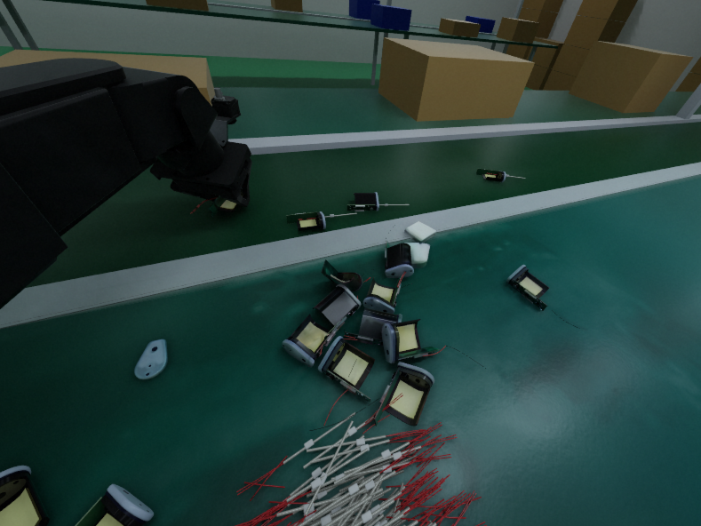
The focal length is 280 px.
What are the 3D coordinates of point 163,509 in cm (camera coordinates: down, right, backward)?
(16.0, -11.8, -21.8)

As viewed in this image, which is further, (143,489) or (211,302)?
(211,302)

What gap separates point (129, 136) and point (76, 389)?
8.34 inches

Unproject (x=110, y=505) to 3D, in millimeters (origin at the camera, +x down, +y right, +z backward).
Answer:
(146, -142, -207)

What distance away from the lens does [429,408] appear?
0.255m

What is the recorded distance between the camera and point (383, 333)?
0.278 metres

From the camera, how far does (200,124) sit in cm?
30.2

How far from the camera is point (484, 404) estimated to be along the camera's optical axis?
25.5 cm

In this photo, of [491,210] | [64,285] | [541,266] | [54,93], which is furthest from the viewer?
[491,210]

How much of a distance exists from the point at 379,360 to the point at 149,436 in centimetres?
18.8

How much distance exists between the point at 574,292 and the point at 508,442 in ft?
0.752

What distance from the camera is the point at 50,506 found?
222 mm

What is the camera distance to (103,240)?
1.358 ft

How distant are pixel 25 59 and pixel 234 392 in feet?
2.769

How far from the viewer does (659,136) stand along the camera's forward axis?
87.4 cm

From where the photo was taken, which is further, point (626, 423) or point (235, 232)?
point (235, 232)

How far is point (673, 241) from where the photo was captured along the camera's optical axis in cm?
42.7
